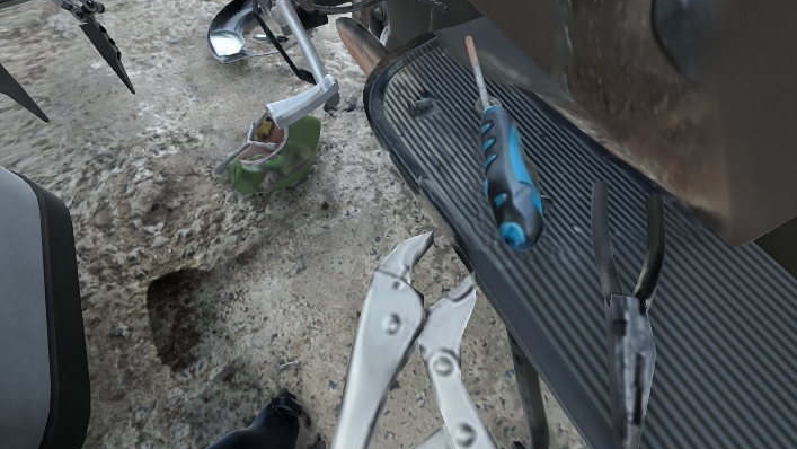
How far is the needle nose pliers at (x=625, y=346) from where the picture was taken? [metres] Answer: 0.169
Give me the in-plane correction for aiming the gripper at the needle nose pliers at (x=625, y=346). [metres] Answer: 0.103 to the right, 0.030 up
